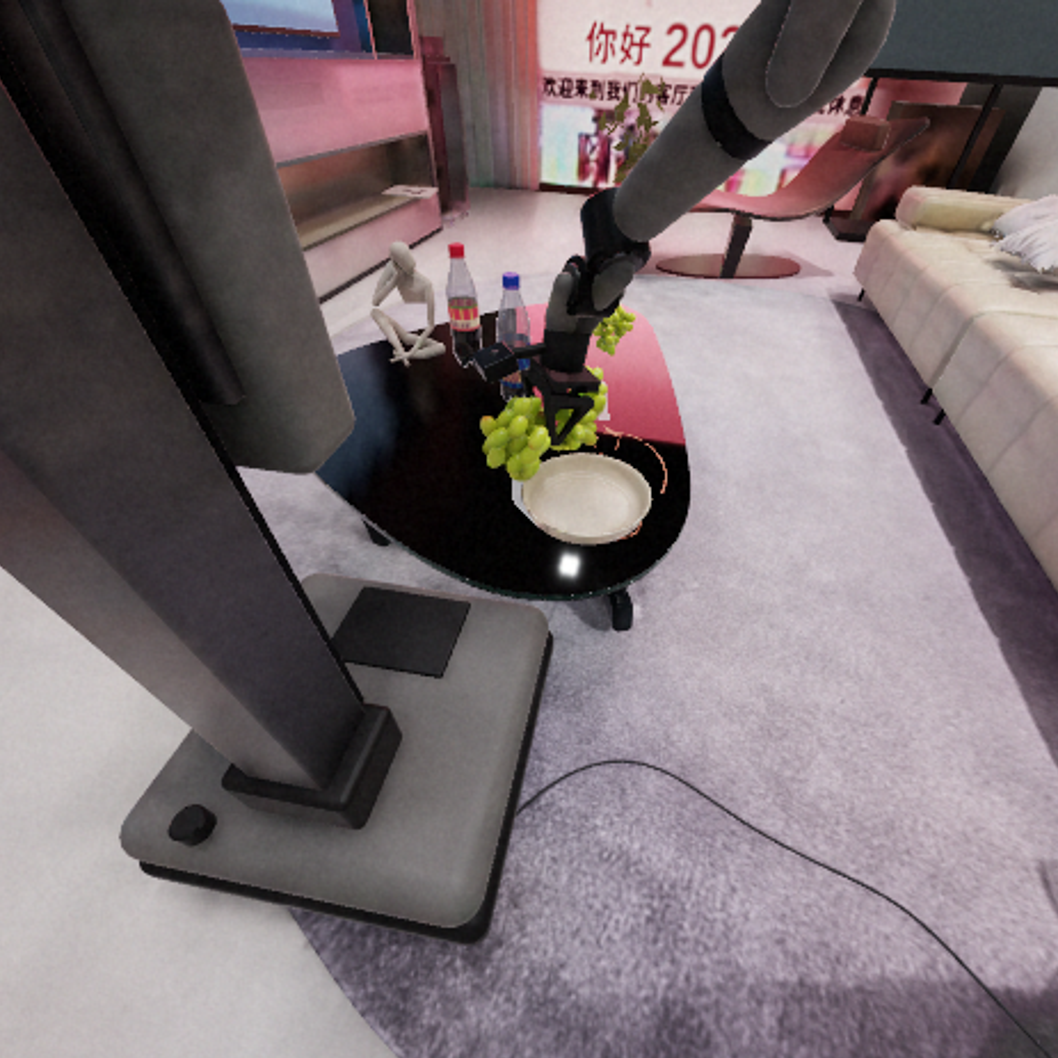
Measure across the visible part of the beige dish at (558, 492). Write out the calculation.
Actual size ~ 19.8 cm
Edges: (521, 498), (650, 498)
Apparent size = 650 - 521 = 129 px
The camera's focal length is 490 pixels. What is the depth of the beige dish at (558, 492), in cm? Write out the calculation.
Distance from the camera = focal length * actual size / apparent size = 490 * 19.8 / 129 = 75.2 cm
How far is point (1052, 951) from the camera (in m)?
0.70
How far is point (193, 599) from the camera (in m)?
0.34
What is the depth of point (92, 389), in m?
0.26
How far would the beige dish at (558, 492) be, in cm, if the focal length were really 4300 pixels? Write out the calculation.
Distance from the camera = focal length * actual size / apparent size = 4300 * 19.8 / 129 = 660.0 cm
